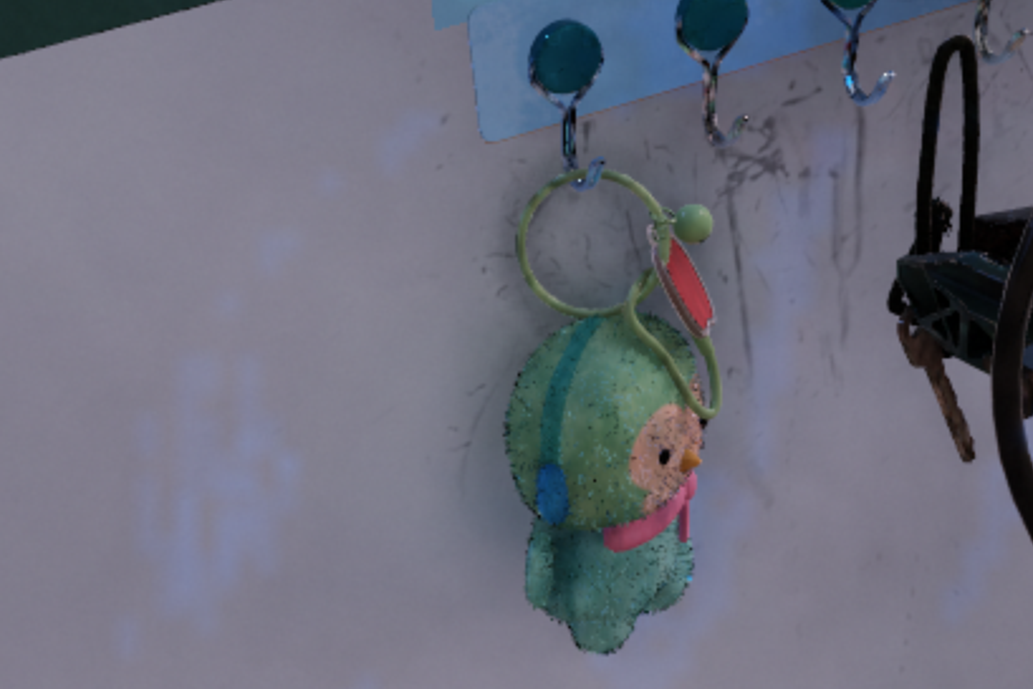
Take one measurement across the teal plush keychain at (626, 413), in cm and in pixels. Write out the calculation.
True size: about 5.9 cm
Edge pixels: (510, 406), (710, 418)
Size in the image = sqrt((710 - 510)^2 + (418 - 406)^2) = 200 px
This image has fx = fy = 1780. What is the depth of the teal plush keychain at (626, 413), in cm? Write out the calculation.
Distance from the camera = focal length * true size / size in the image = 1780 * 5.9 / 200 = 52.5 cm
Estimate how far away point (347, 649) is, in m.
0.578
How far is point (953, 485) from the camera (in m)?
0.620
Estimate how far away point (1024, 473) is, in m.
0.356
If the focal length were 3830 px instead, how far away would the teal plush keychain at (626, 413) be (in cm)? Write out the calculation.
Distance from the camera = focal length * true size / size in the image = 3830 * 5.9 / 200 = 113.0 cm
